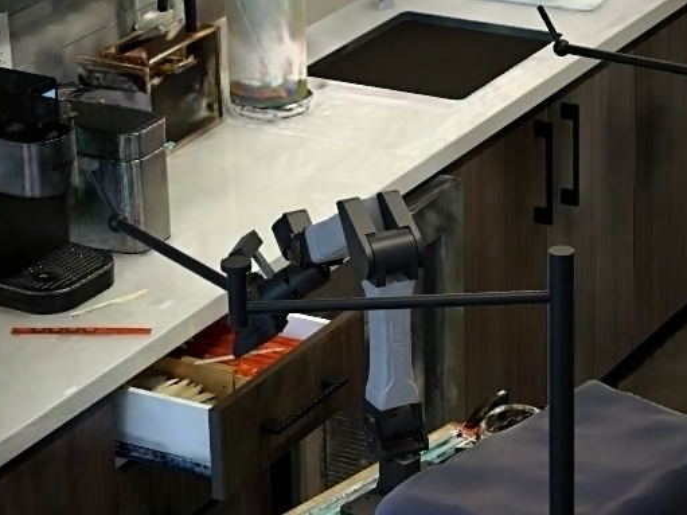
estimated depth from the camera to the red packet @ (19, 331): 444 centimeters.
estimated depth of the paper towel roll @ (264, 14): 524 centimeters.
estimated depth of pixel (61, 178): 443 centimeters.
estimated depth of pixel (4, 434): 411 centimeters.
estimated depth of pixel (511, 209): 550 centimeters.
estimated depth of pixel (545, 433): 391 centimeters.
